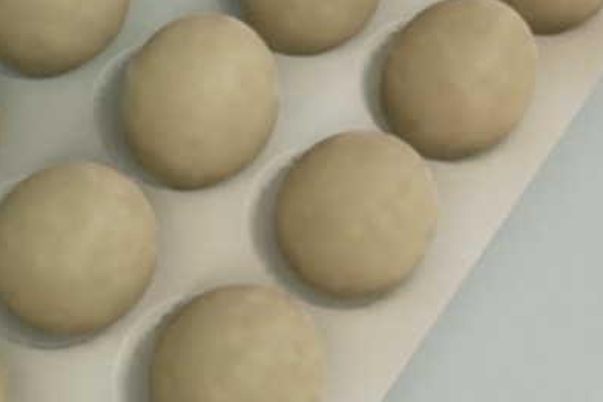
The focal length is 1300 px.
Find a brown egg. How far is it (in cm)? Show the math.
Location: (214, 121)
Opposite edges: (124, 138), (274, 63)
Apparent size = sqrt((274 - 124)**2 + (138 - 63)**2) = 168 px
Real size ~ 4.4 cm
Depth = focal length * real size / apparent size = 1300 * 4.4 / 168 = 34.0 cm
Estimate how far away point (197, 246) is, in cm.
32.7
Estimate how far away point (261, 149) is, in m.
0.340
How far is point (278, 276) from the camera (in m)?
0.345
